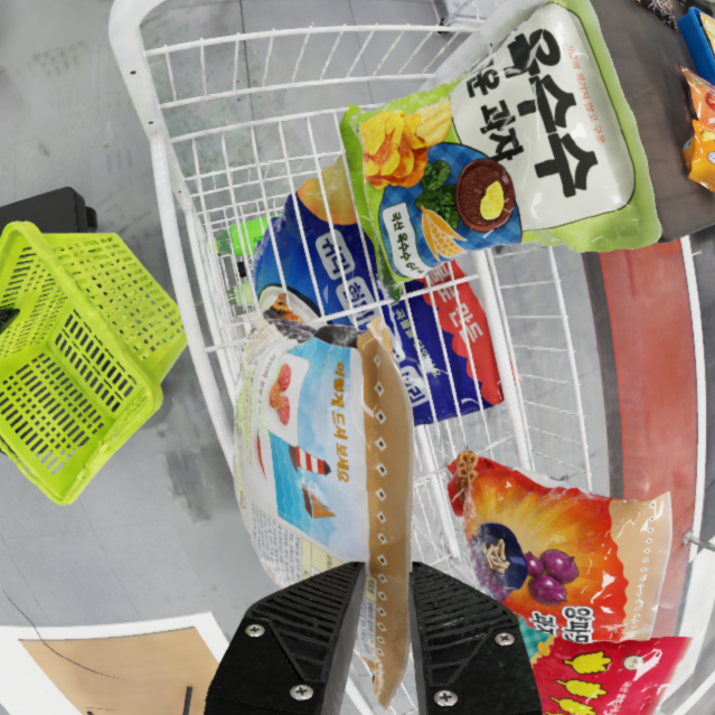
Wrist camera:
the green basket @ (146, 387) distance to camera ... 0.39 m
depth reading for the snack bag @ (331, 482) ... 0.15 m
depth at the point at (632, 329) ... 1.61 m
